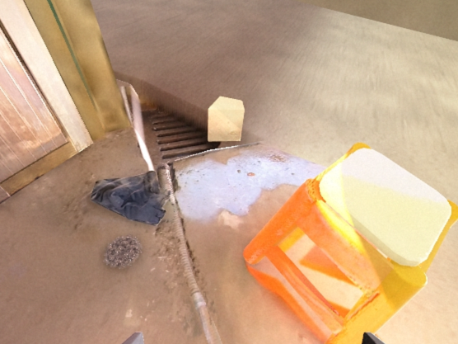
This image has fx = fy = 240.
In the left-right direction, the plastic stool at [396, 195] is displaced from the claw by 9.1 in to the right.
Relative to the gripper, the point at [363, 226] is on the right.
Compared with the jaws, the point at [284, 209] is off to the right.
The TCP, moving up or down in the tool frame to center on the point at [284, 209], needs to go 2.6 in down.
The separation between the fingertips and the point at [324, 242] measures 11.8 in.
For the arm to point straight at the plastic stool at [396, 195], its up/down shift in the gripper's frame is 1.0 in down.
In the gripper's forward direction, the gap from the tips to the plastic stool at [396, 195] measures 10.7 in.
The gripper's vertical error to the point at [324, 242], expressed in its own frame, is 3.9 in down.
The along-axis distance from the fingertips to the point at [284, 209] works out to 12.2 in.
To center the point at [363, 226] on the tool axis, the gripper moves 6.2 in to the right and 2.1 in down.
